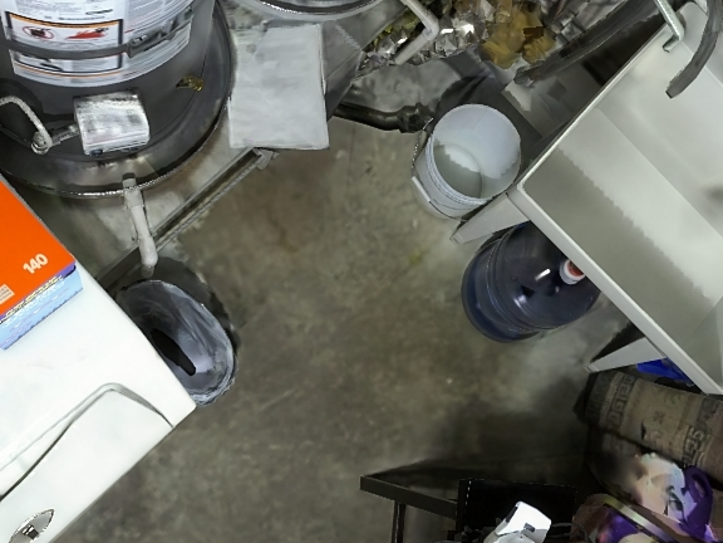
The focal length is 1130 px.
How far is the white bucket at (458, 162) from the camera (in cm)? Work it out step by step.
Actual size ≈ 32.9 cm
Endpoints: (415, 198), (509, 120)
Size in the image = √((509 − 415)² + (198 − 120)²) = 122 px
Depth = focal length × actual size / size in the image = 1130 × 32.9 / 122 = 304.7 cm
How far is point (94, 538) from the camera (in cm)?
264.1
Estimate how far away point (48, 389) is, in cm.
179.1
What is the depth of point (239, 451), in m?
2.76
